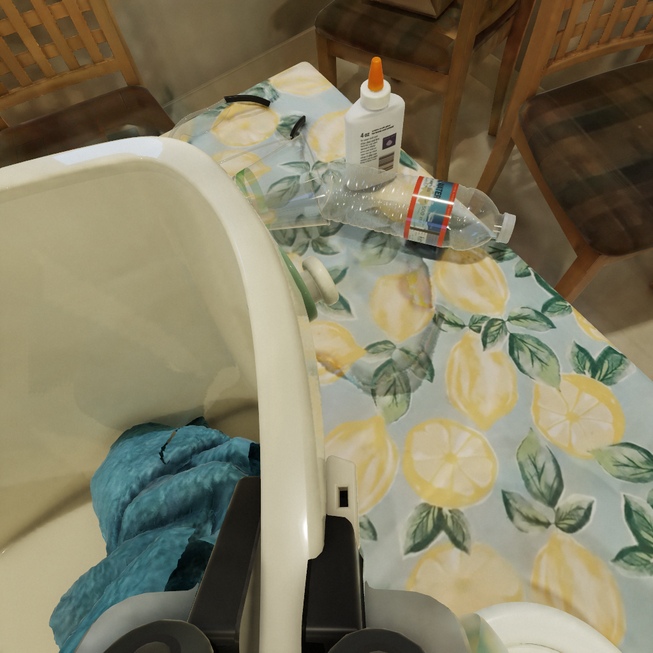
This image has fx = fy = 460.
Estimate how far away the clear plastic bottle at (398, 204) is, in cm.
45.5
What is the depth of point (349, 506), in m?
0.074
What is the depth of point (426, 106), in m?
1.637
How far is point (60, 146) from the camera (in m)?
1.009
